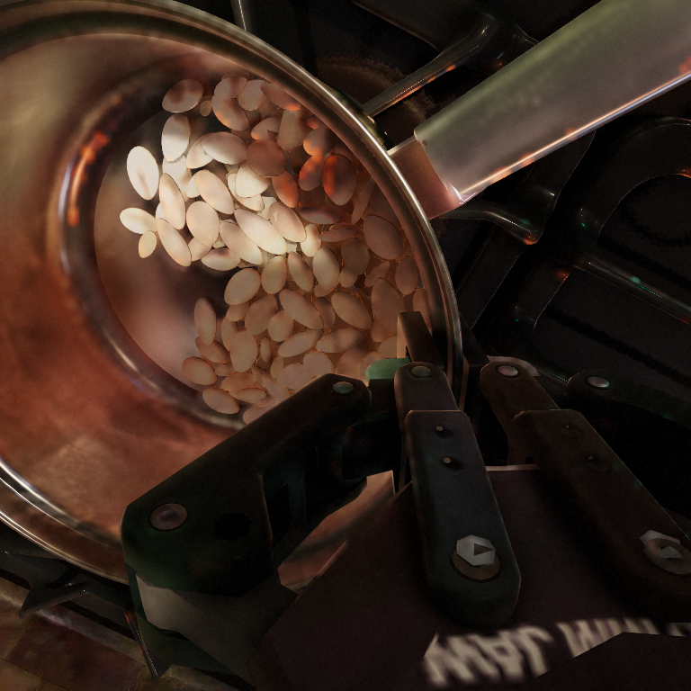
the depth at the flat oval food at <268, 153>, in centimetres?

20.4

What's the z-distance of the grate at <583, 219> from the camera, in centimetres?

24.3

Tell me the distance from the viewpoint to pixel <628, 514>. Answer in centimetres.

8.1

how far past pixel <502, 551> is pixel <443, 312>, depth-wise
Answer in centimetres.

7.0

